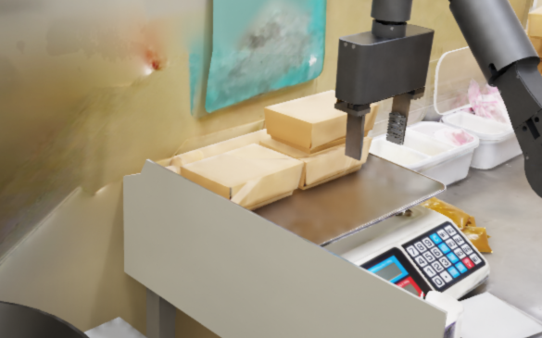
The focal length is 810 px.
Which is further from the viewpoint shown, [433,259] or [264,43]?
[264,43]

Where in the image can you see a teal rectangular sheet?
[257, 42]

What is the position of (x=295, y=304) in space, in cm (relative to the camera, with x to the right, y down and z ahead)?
(2.7, 15.5, 93.6)

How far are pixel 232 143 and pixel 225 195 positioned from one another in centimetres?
20.4

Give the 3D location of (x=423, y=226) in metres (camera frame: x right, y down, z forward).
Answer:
(0.213, 0.080, 1.142)

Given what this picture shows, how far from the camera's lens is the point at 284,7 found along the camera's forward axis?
4.054 ft

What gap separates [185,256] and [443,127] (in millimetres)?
673

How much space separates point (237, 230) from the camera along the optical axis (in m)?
0.977

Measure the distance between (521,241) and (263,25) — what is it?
526 millimetres

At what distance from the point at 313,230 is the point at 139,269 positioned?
272 mm

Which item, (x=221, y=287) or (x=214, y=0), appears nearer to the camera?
(x=221, y=287)

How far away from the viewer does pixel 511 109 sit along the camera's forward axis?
0.869 metres

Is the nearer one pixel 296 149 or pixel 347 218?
pixel 347 218

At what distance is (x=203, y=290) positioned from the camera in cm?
105.9

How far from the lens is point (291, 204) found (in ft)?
3.670

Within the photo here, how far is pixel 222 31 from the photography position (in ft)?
3.796

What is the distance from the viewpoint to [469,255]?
3.737 ft

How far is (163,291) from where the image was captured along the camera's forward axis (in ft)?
3.699
